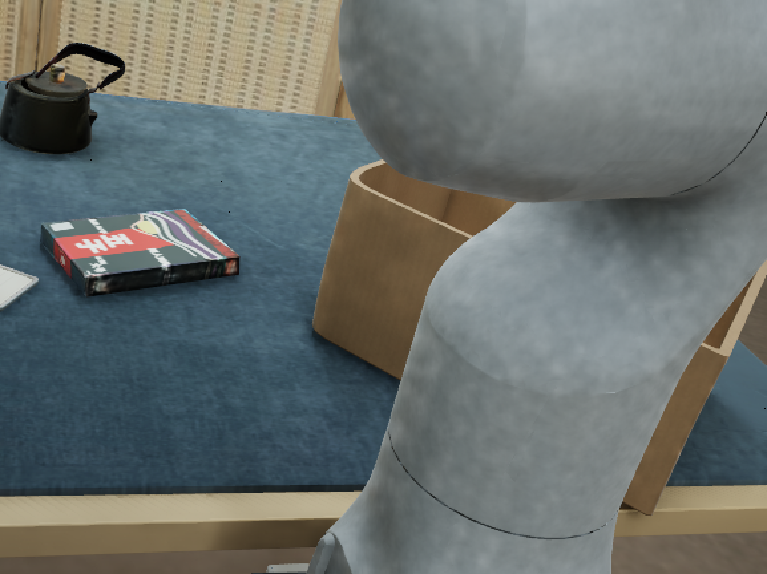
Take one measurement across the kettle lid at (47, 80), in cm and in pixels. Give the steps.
Real size: about 5.9 cm
Opposite edges: (25, 80), (83, 80)
Size in pixels = 83 - 25 = 58 px
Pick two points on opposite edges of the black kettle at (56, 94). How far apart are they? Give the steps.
Real size: about 12.2 cm
Opposite edges: (30, 151), (82, 42)
Size in pixels = sqrt((82 - 30)^2 + (151 - 42)^2) = 121 px
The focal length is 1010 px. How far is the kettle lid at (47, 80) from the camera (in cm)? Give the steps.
Depth = focal length * real size / size in pixels = 1010 * 5.9 / 58 = 102.7 cm
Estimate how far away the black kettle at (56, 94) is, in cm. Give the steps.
Depth = focal length * real size / size in pixels = 1010 * 12.2 / 121 = 101.8 cm
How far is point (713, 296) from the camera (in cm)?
38.9
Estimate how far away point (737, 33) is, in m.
0.320
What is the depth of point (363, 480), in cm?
67.3
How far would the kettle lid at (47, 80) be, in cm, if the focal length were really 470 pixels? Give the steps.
Depth = focal length * real size / size in pixels = 470 * 5.9 / 58 = 47.8 cm
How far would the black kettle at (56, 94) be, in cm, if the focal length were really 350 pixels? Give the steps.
Depth = focal length * real size / size in pixels = 350 * 12.2 / 121 = 35.3 cm
